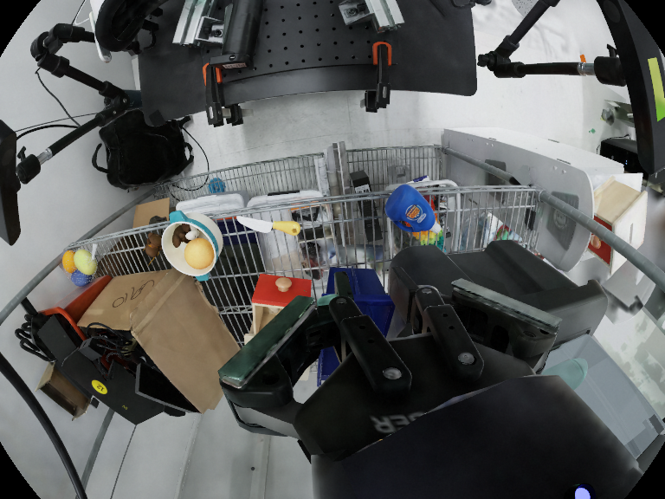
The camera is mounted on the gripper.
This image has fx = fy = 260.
Q: nearer the camera? pixel (190, 85) or pixel (370, 402)
A: pixel (370, 402)
Q: How far does the blue toy bottle at (400, 204) lie from the point of view of this shot?
A: 45 cm
Q: Work out how far pixel (526, 126) is from the camera's viewpoint.
A: 105 cm
Q: Which is further off, pixel (261, 237) or pixel (225, 379)?
A: pixel (261, 237)
Q: What is the true 3D distance from pixel (291, 303) to the blue toy bottle at (400, 204)?
A: 38 cm
